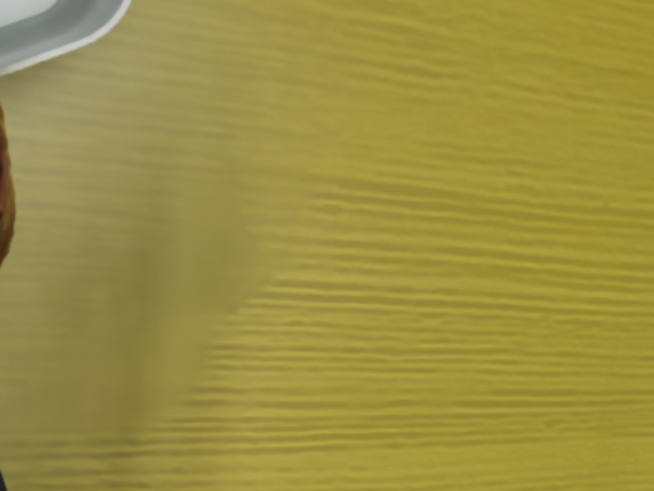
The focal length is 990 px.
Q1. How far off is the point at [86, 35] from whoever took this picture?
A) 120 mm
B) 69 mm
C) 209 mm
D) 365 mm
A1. C

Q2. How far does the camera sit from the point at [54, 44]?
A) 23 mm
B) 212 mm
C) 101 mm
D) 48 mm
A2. B

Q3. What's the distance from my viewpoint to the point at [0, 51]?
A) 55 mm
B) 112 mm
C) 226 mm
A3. C

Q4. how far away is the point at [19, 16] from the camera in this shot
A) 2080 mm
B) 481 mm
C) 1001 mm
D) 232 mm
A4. D

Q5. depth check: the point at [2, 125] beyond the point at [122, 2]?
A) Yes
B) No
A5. B

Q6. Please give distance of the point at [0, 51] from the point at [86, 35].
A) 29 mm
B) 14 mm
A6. A

